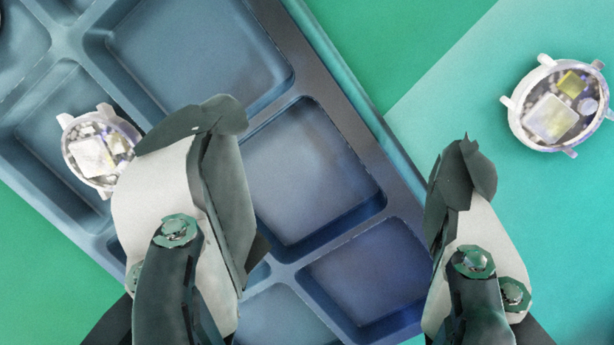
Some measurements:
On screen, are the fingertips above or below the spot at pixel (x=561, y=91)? below
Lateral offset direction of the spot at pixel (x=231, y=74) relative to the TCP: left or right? left
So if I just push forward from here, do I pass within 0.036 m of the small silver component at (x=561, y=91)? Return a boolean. false
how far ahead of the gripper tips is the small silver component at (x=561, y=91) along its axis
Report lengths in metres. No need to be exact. 0.05 m
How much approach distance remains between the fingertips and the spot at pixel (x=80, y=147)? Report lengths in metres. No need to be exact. 0.03 m
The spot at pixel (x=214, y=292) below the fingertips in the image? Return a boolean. true
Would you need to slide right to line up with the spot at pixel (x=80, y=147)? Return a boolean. false
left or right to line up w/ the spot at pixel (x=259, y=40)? left
